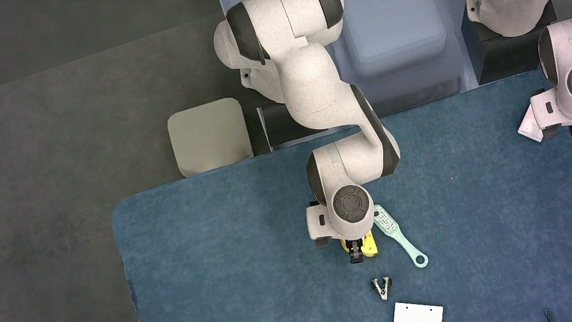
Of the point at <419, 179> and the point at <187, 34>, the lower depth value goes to the point at <419, 179>.
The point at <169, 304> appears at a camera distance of four hundred thirty-eight centimetres.
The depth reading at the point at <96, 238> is five hundred nineteen centimetres.
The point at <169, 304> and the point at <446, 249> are fifty-nine centimetres apart.
